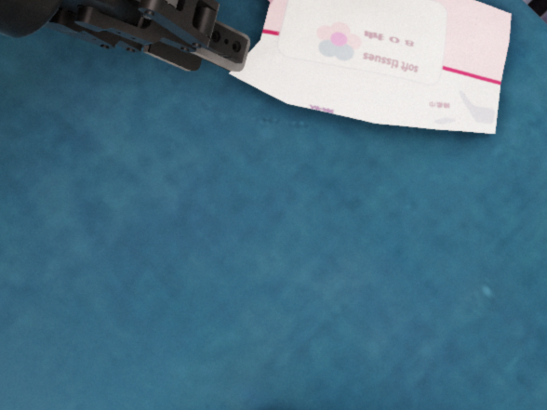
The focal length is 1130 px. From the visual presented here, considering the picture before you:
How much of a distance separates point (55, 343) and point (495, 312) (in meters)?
0.286

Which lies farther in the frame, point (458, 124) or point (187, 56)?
point (458, 124)

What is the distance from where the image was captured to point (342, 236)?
736 millimetres

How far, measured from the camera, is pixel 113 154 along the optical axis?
28.48 inches

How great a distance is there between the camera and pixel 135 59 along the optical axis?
72.9 cm

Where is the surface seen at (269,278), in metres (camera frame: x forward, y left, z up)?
(0.729, 0.003, -0.047)

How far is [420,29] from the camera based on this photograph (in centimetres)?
72.5

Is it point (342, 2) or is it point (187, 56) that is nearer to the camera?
point (187, 56)

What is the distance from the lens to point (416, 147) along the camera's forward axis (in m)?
0.745

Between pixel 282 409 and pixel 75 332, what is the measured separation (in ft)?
0.461

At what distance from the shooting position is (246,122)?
734 mm

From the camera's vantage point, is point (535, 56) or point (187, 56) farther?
point (535, 56)

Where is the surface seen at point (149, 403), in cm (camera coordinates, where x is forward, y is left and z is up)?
(71.6, 7.9, -12.6)

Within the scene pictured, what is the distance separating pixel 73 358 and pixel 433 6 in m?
0.323

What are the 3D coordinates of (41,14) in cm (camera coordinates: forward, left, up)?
(55.8, 11.4, 9.4)

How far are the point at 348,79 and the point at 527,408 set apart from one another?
0.246 metres

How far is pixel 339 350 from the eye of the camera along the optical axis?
73.1 centimetres

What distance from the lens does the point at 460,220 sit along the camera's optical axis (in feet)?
2.445

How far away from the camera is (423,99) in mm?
719

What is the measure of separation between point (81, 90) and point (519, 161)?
0.955 feet

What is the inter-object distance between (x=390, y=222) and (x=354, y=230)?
0.079 feet
